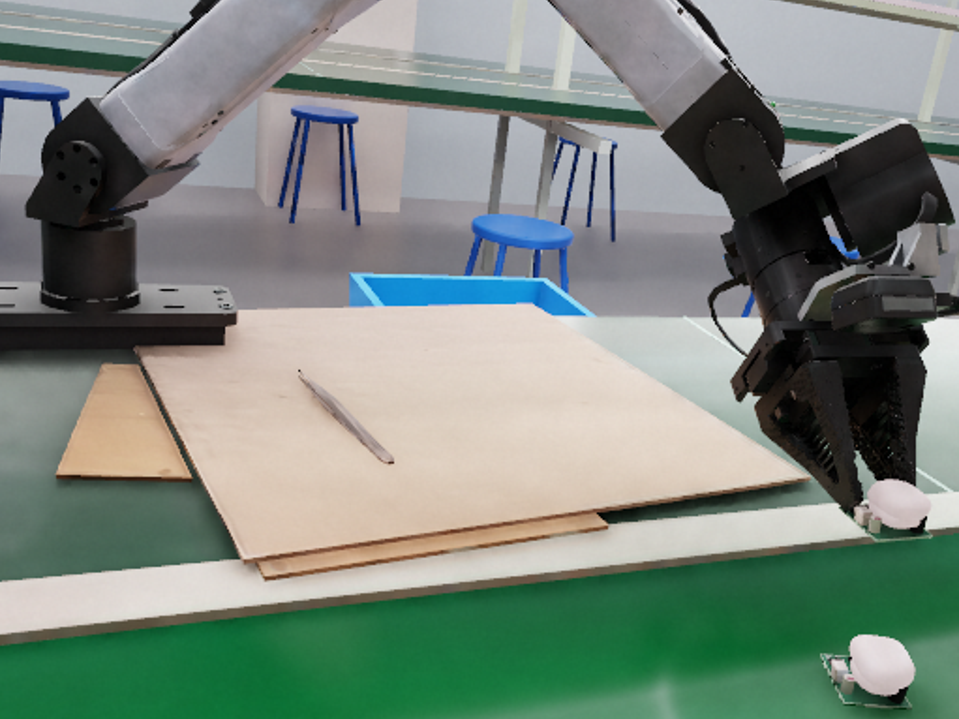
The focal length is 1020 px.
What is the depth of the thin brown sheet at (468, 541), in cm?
58.2
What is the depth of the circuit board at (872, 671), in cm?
51.0
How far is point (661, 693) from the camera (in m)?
0.476
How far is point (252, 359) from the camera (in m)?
0.755
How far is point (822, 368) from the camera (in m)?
0.554
